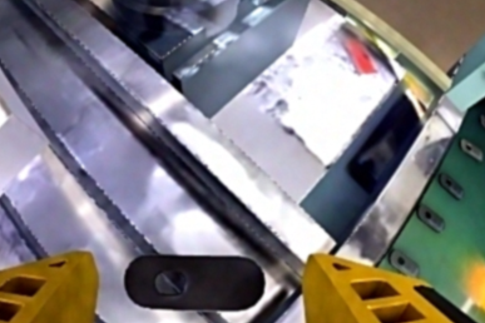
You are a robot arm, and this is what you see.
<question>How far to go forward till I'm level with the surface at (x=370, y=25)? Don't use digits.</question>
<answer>Twenty-one centimetres</answer>
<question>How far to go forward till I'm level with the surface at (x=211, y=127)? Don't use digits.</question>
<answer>Five centimetres</answer>
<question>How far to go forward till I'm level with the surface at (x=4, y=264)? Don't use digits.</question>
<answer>One centimetre</answer>
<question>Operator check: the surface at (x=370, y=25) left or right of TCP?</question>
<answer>Right</answer>
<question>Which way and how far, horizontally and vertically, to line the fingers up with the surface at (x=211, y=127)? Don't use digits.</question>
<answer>Right by zero centimetres, up by two centimetres</answer>
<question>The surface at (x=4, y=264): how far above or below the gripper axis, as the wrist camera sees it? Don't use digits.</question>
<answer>Down by two centimetres</answer>
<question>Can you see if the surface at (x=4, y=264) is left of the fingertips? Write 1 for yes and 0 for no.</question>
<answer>1</answer>
